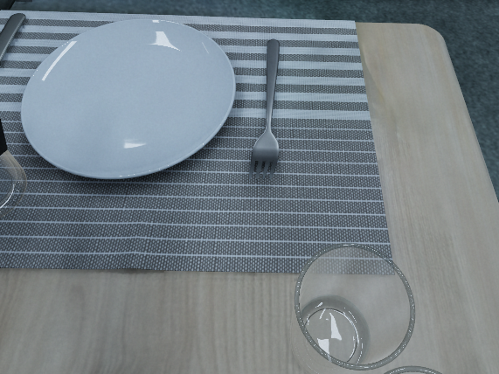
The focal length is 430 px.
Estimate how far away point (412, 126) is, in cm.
43.0
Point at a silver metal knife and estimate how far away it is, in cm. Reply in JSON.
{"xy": [7, 38], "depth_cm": 47.2}
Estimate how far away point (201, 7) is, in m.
1.446
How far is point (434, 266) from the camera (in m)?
0.347
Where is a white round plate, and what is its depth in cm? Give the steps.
Position in the image: (107, 92)
Edges: (22, 129), (233, 69)
Size in pixels = √((233 − 22)² + (129 − 69)²) = 219 px
Actual size ≈ 20.2 cm
Distance from the camera = focal length × actual size ÷ size in pixels = 430 × 20.2 ÷ 219 = 39.7 cm
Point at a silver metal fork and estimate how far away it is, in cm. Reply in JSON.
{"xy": [264, 153], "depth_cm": 39.8}
